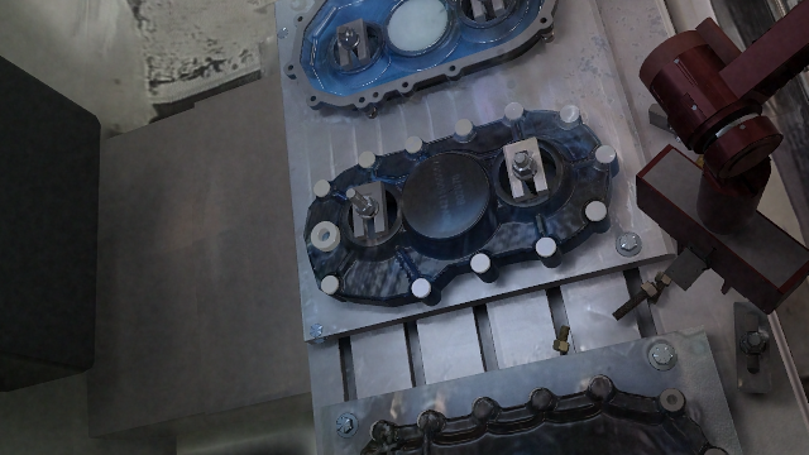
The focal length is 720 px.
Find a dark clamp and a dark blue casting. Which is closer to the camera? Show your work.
Dark clamp: at (748, 344), depth ≈ 77.7 cm
Dark blue casting: at (454, 177), depth ≈ 92.4 cm
Comparison: 77.7 < 92.4
Closer to the camera: dark clamp
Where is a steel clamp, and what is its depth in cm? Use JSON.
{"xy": [531, 144], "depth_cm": 89.6}
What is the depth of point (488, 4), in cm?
103.7
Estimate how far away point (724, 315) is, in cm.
85.1
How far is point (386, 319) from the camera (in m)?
0.972
